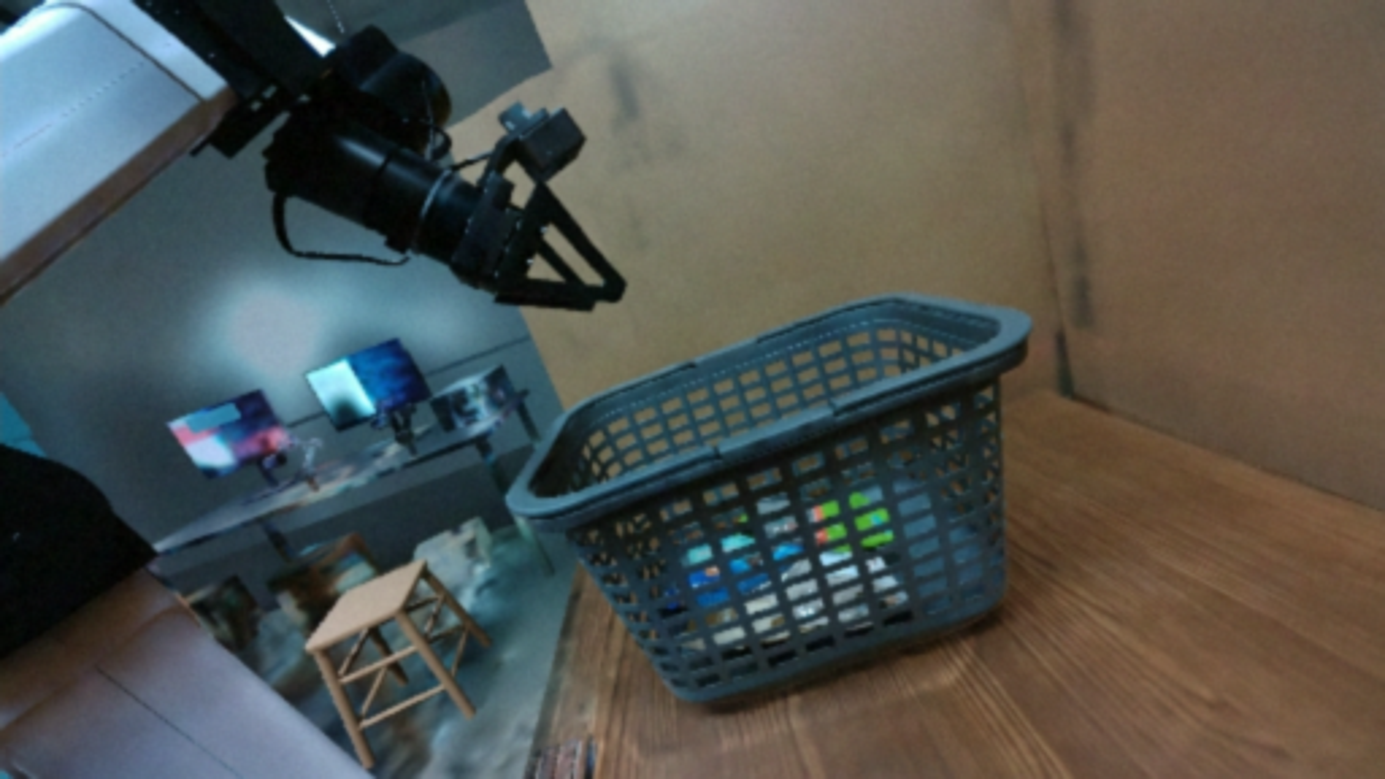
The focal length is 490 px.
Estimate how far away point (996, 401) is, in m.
0.374
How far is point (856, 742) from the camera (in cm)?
39.8
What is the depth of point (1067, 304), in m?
0.677
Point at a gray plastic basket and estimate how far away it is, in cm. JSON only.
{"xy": [926, 569], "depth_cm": 50.3}
